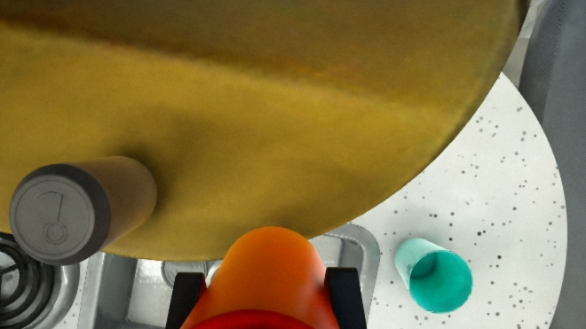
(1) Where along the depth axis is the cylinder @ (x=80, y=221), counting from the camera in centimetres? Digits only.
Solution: 12.3
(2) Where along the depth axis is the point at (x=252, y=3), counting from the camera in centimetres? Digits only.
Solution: 17.4
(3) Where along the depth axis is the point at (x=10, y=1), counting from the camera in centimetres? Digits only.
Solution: 17.3
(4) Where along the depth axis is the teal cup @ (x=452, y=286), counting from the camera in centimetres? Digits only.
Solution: 39.1
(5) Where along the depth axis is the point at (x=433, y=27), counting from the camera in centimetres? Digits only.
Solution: 17.6
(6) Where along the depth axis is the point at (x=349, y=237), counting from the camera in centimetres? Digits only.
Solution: 42.7
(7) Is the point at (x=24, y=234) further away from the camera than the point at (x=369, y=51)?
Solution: Nope
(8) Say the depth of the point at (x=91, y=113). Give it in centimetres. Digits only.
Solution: 17.5
